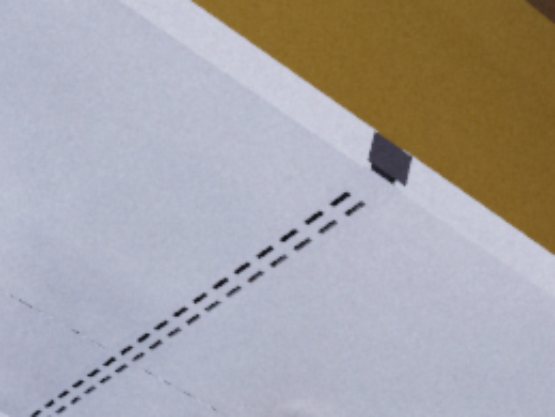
What distance is there between the spot at (346, 379) and the spot at (90, 110) in centimetres? Leave out the unit. 27.8
What is the distance between the camera and the spot at (24, 379) in centimetres? Leave out the unit. 93.3
Out of the spot at (346, 379) and the spot at (56, 35), which one is the farther away? spot at (346, 379)
What's the as-the-crow-flies distance from the spot at (150, 161) to the spot at (24, 379) in centimetres? Leave out the unit. 31.1
If I'm looking through this camera, how far away is the spot at (90, 110) in centimetres? Leave out the unit. 67.4
If you measured from the camera, would the spot at (67, 43) or the spot at (118, 212) be closer? spot at (67, 43)
